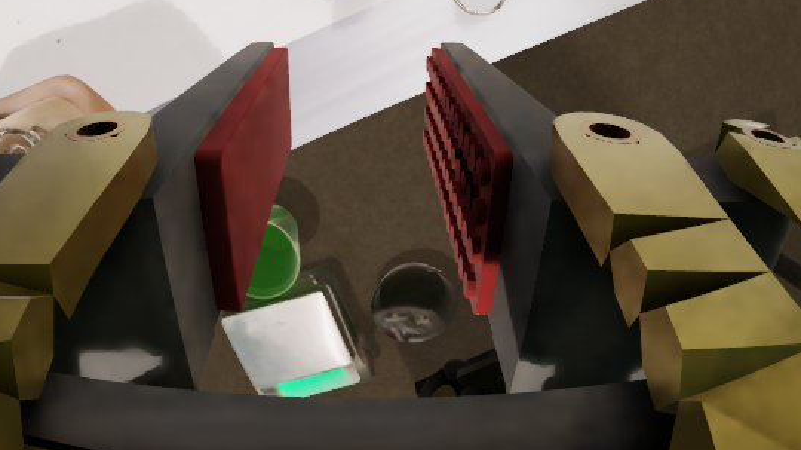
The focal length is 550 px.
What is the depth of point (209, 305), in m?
0.06
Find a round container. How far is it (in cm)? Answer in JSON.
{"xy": [426, 309], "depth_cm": 61.4}
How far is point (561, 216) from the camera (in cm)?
4.3
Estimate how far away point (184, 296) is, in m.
0.05
